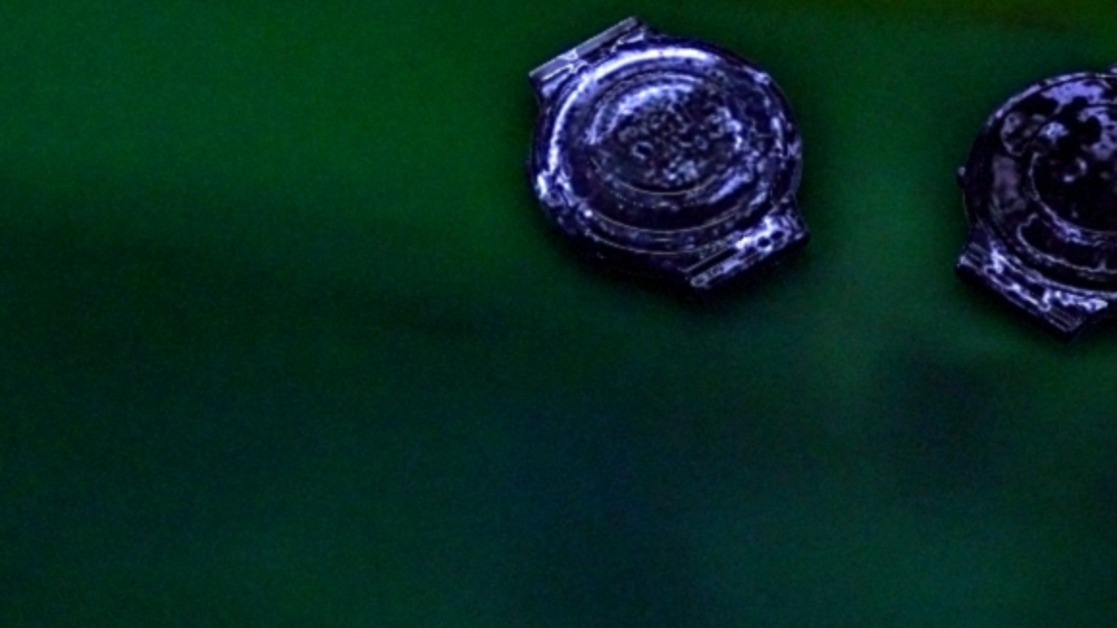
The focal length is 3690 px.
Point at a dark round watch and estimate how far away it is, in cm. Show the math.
Pixel: (630, 112)
Edges: (551, 223), (785, 96)
Apparent size = √((785 − 551)² + (223 − 96)²) = 266 px
Actual size ≈ 4.8 cm
Depth = focal length × actual size ÷ apparent size = 3690 × 4.8 ÷ 266 = 66.6 cm
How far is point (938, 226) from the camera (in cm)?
64.3
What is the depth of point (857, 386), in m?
0.627
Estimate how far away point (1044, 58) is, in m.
0.661
